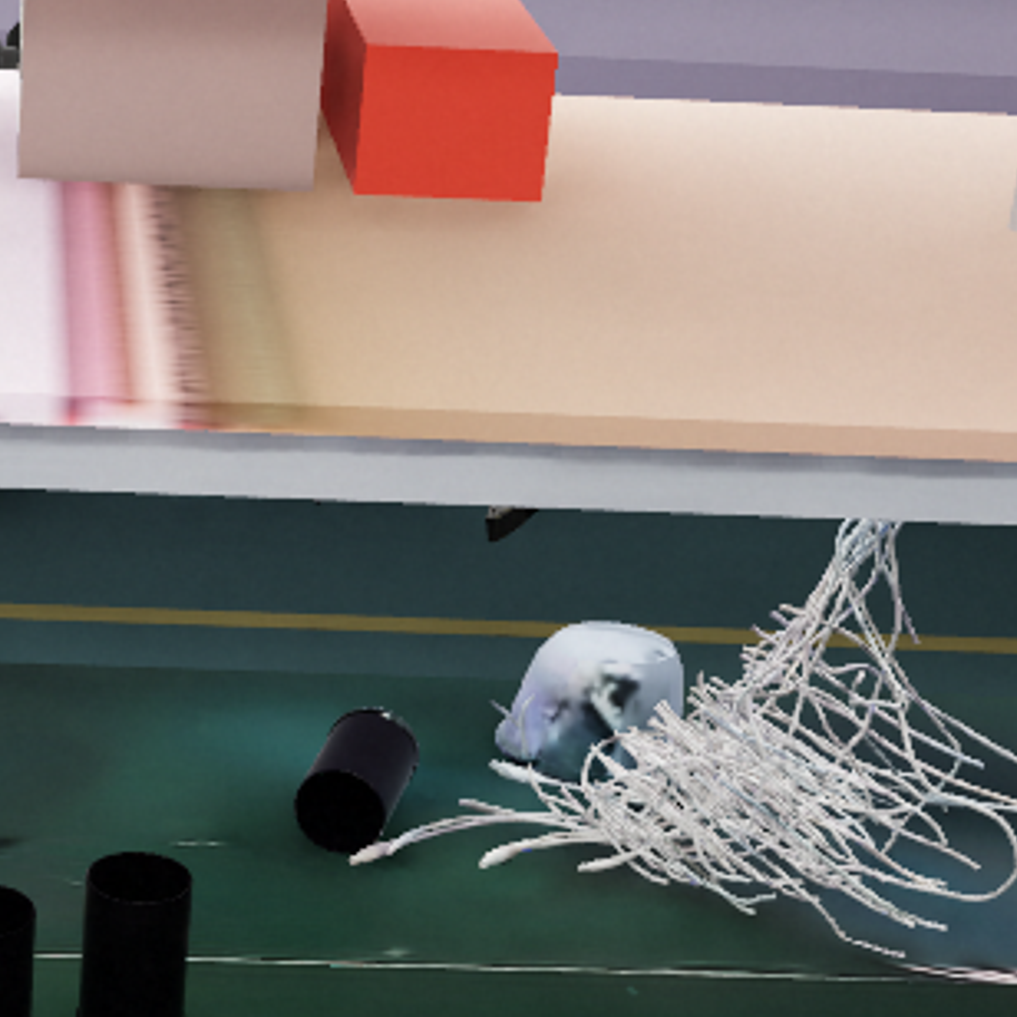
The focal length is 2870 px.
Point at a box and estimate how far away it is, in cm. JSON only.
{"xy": [186, 77], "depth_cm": 133.8}
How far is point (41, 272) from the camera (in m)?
1.22
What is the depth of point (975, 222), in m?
1.38
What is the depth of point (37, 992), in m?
1.69
